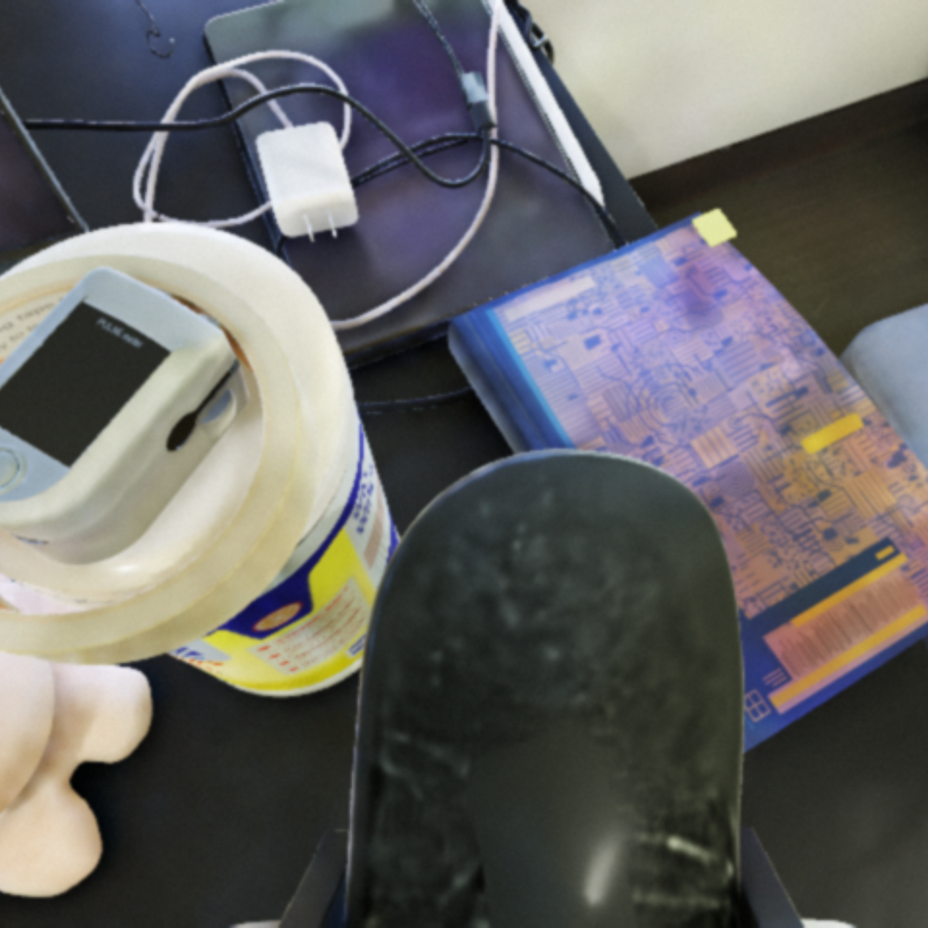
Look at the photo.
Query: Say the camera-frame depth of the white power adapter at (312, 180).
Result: Depth: 44.3 centimetres.
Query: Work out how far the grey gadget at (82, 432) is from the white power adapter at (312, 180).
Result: About 31.3 centimetres.
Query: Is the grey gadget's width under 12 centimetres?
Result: Yes
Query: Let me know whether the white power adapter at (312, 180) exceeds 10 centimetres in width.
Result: No
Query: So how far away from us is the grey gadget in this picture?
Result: 16.7 centimetres or so.
